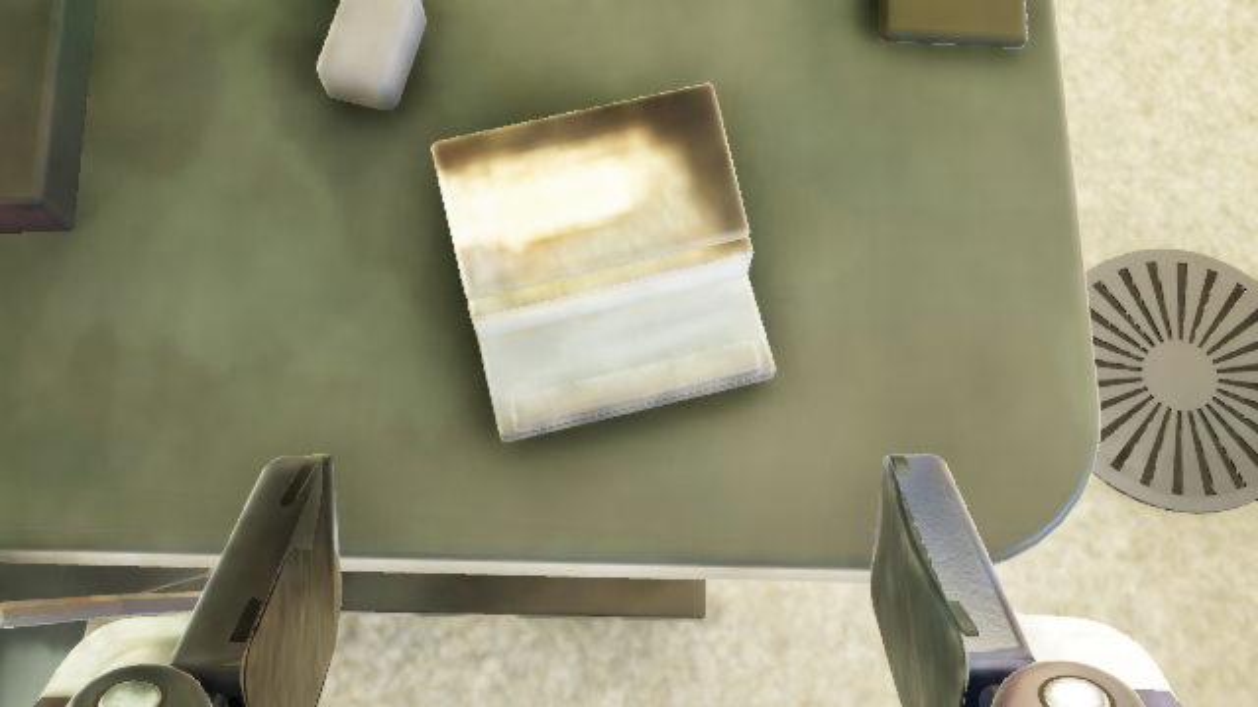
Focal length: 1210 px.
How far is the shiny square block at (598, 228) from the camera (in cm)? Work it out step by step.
Actual size ≈ 4.5 cm
Edges: (571, 112), (642, 410)
Size in pixels = √((642 − 571)² + (410 − 112)²) = 306 px
Distance = focal length × actual size / size in pixels = 1210 × 4.5 / 306 = 17.8 cm
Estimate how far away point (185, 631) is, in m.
0.113
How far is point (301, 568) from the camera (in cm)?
12.8
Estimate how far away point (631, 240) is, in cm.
17.8
